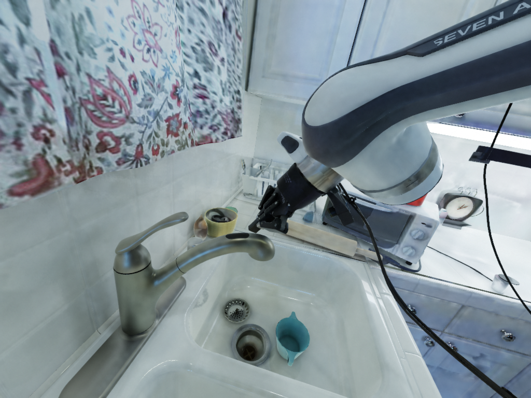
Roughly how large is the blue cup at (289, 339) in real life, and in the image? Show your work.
Physical size ≈ 10.0 cm
Opposite edges: (277, 349), (306, 327)
Size in pixels = √((306 − 277)² + (349 − 327)²) = 36 px
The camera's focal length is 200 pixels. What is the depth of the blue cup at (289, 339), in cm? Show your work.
Distance = focal length × physical size / size in pixels = 200 × 10.0 / 36 = 55.6 cm
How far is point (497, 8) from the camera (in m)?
0.12
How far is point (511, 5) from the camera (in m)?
0.11
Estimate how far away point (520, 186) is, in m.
1.03
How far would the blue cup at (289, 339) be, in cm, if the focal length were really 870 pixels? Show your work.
Distance = focal length × physical size / size in pixels = 870 × 10.0 / 36 = 241.7 cm
